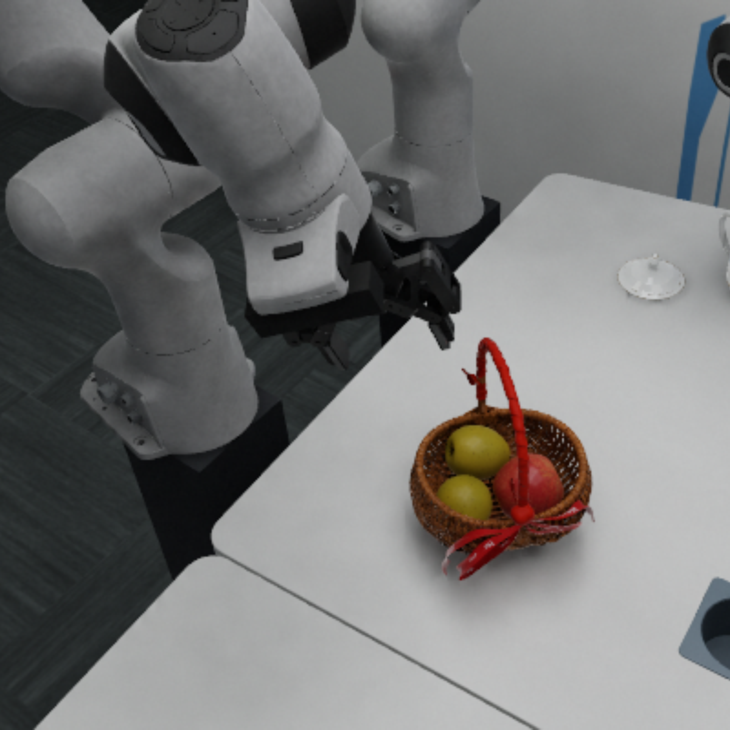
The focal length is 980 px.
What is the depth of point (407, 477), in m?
1.102
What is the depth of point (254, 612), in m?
0.981
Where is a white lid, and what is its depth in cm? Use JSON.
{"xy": [657, 271], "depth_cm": 132.4}
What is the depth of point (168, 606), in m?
0.988
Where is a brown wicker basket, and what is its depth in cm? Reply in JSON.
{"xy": [526, 524], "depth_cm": 93.5}
